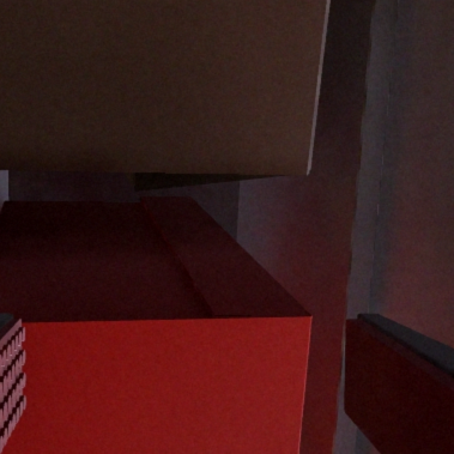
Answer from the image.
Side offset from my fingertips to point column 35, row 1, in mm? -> left: 45 mm
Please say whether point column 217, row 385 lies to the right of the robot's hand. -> yep
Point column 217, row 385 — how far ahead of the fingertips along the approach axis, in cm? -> 5.9 cm
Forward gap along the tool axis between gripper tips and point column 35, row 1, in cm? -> 6.5 cm
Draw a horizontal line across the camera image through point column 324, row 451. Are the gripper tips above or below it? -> above
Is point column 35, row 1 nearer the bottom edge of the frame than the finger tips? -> nope
